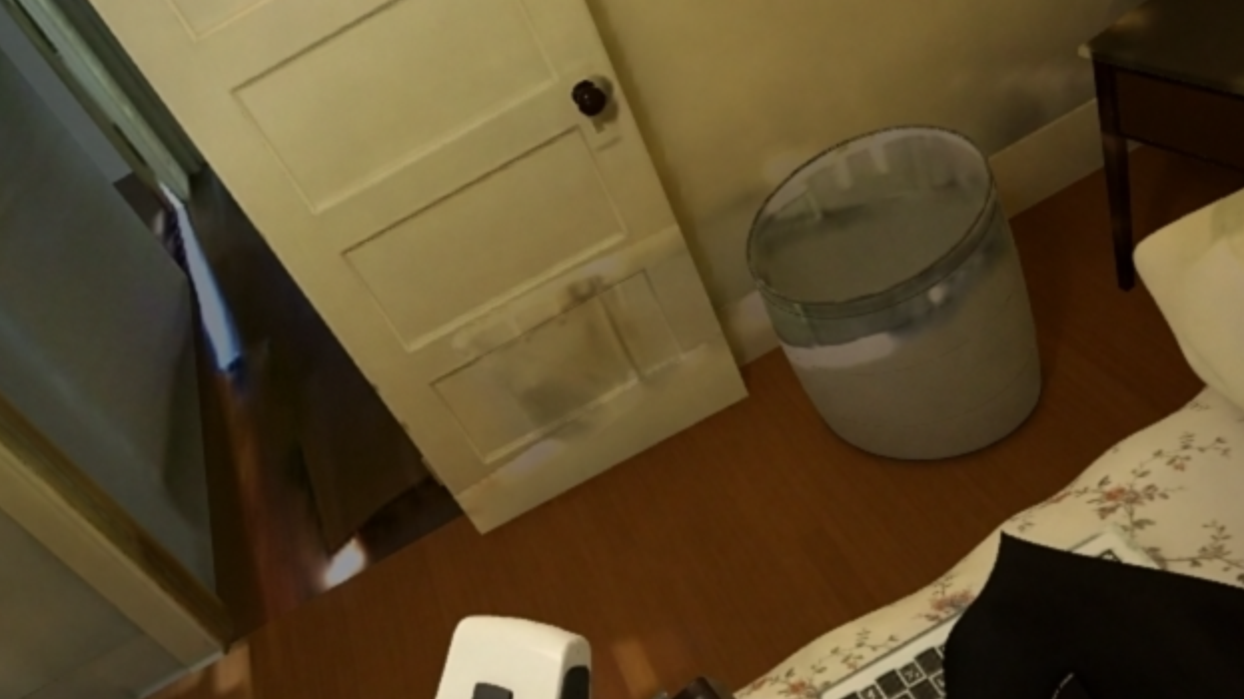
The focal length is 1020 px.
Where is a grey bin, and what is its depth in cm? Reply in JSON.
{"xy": [927, 334], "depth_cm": 174.0}
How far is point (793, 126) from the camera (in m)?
2.14
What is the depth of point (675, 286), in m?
2.14
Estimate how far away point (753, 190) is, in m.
2.20
